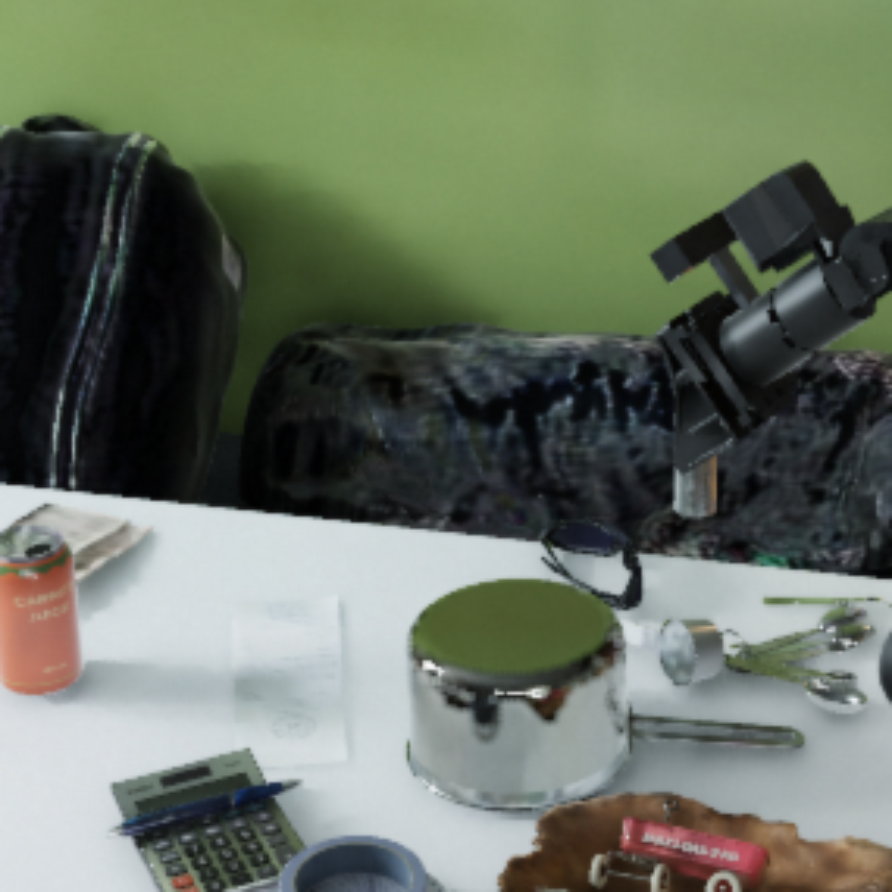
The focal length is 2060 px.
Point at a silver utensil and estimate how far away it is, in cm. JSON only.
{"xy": [693, 646], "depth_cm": 166.4}
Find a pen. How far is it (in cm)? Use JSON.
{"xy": [170, 812], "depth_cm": 141.1}
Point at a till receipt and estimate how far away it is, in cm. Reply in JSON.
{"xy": [305, 730], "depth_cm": 155.7}
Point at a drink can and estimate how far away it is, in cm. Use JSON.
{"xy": [45, 589], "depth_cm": 154.9}
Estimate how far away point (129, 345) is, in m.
2.100
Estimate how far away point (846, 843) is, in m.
1.384
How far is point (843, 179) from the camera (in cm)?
225.4
